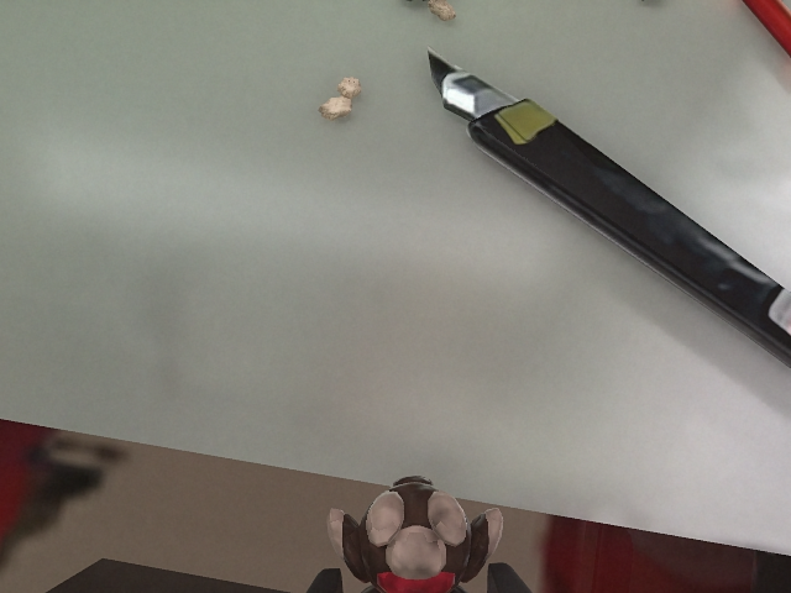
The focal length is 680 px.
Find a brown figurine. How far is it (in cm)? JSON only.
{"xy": [413, 529], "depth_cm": 9.2}
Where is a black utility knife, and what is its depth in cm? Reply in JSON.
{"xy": [716, 289], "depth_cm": 17.4}
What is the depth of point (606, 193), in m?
0.177
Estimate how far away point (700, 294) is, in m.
0.176
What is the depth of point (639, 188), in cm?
17.8
